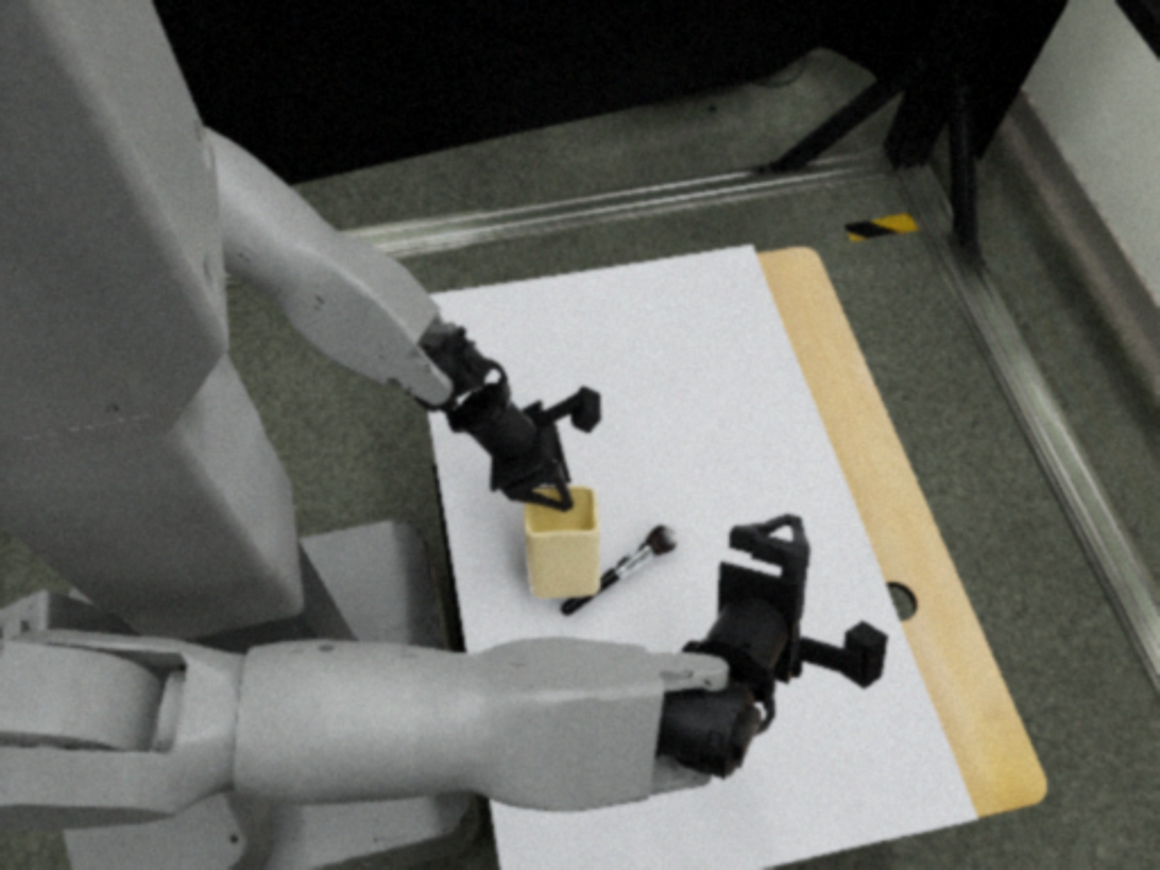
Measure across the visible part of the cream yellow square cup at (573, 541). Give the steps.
Real size ≈ 8.1 cm
Edge pixels: (525, 541), (600, 541)
Size in the image = 600 - 525 = 75 px
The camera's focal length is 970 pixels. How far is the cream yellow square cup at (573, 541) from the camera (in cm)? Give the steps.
Depth = focal length × real size / size in the image = 970 × 8.1 / 75 = 104.8 cm
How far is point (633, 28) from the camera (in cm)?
215.2
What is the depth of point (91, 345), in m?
0.576
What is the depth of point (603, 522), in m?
1.188
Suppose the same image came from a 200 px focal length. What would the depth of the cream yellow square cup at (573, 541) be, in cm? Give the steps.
Depth = focal length × real size / size in the image = 200 × 8.1 / 75 = 21.6 cm
